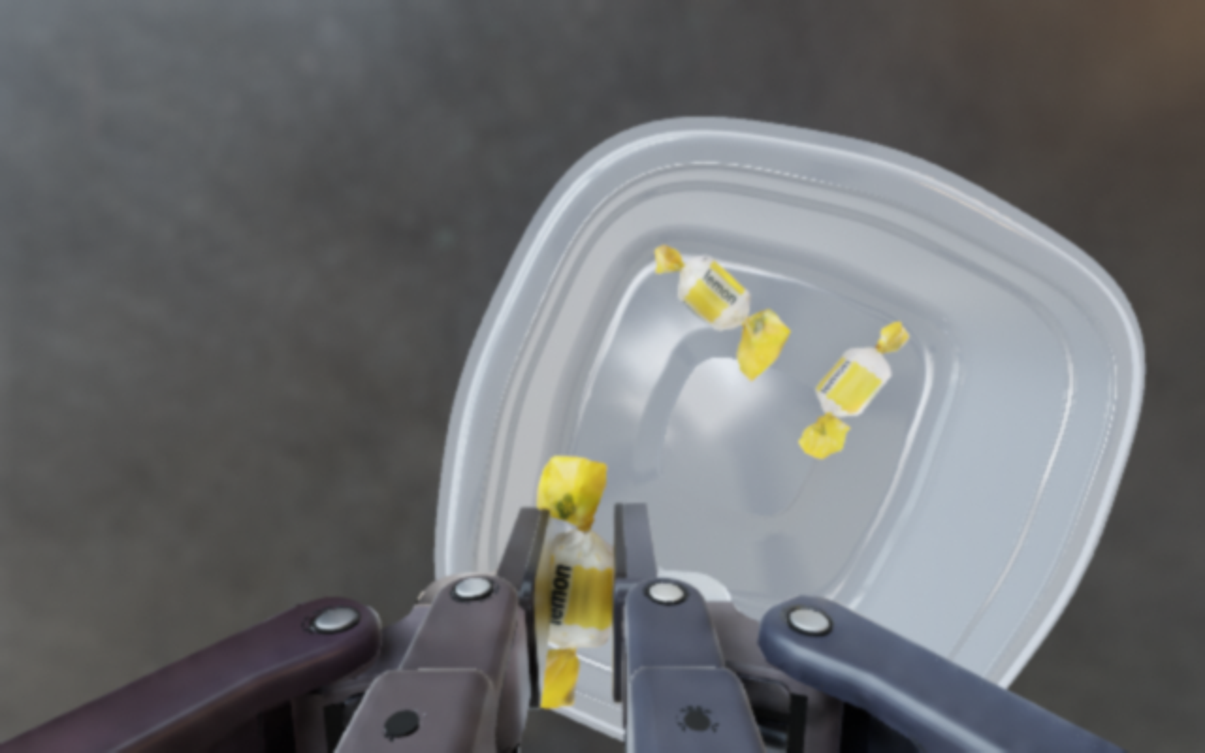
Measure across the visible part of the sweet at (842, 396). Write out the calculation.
Real span ≈ 5.1 cm
Opposite edges: (805, 452), (893, 321)
Span in the image = sqrt((893 - 805)^2 + (452 - 321)^2) = 158 px
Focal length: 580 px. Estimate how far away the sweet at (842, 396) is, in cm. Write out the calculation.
Distance = focal length * real span / span in the image = 580 * 5.1 / 158 = 18.7 cm
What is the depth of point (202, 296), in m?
0.20
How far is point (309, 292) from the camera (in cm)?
19.7
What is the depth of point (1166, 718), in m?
0.23
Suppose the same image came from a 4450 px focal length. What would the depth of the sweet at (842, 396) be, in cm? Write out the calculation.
Distance = focal length * real span / span in the image = 4450 * 5.1 / 158 = 143.6 cm
